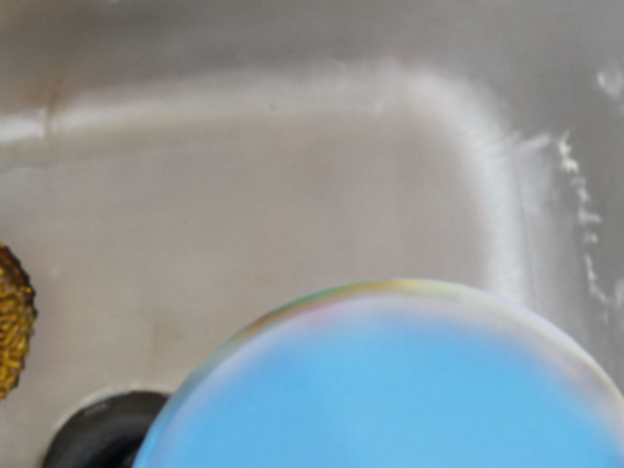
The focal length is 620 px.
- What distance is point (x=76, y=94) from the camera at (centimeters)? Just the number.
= 25.5
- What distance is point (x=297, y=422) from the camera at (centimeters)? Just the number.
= 6.7
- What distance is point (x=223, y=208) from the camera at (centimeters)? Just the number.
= 24.8
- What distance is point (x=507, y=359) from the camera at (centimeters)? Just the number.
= 6.6
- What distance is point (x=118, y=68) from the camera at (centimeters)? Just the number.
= 24.7
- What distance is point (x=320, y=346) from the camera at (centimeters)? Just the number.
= 6.9
